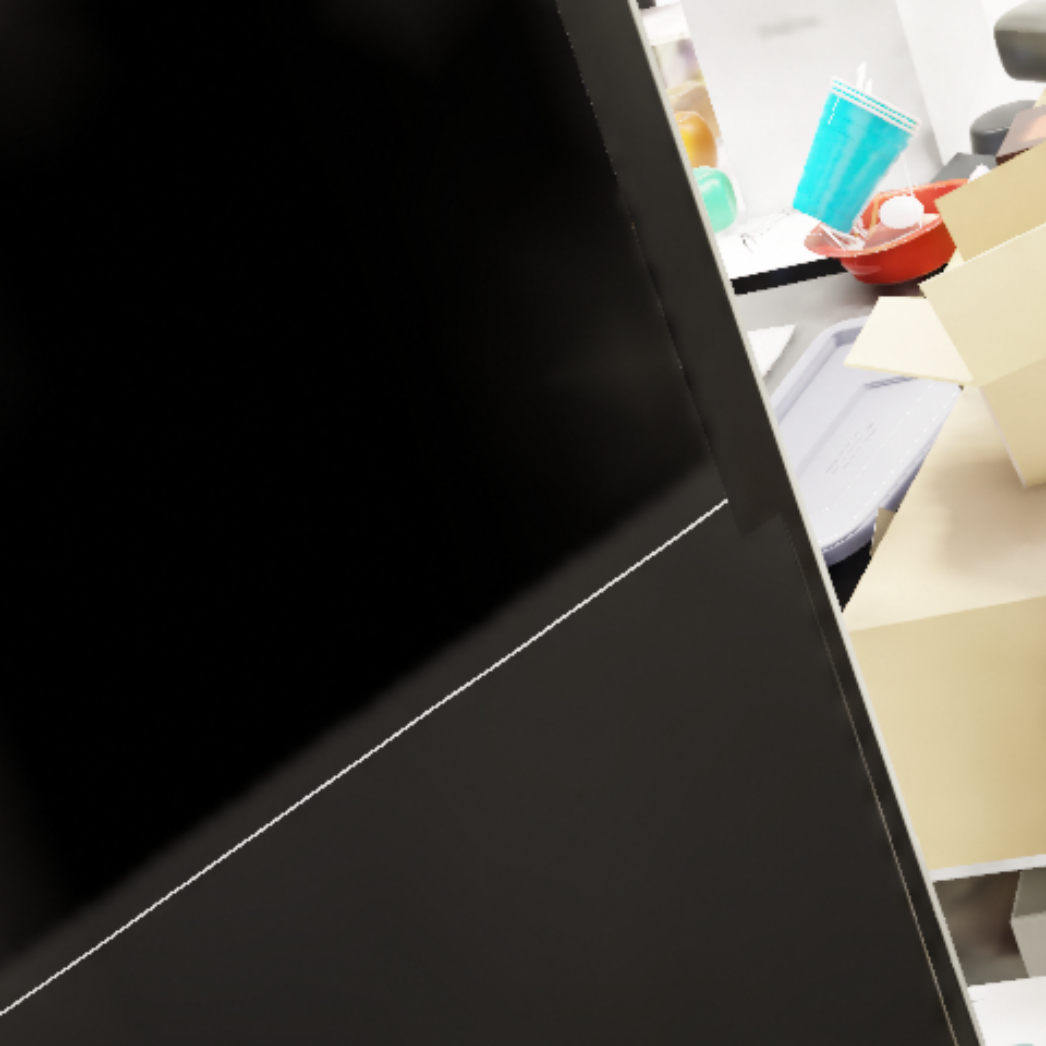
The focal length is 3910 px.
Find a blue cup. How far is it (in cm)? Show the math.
Position in the image: (846, 175)
Edge pixels: (801, 212), (879, 98)
Size in pixels = √((879 − 801)² + (212 − 98)²) = 138 px
Real size ≈ 13.0 cm
Distance = focal length × real size ÷ size in pixels = 3910 × 13.0 ÷ 138 = 368.3 cm
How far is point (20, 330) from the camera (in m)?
2.191
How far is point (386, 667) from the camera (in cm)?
222.3
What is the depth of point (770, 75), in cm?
414.5
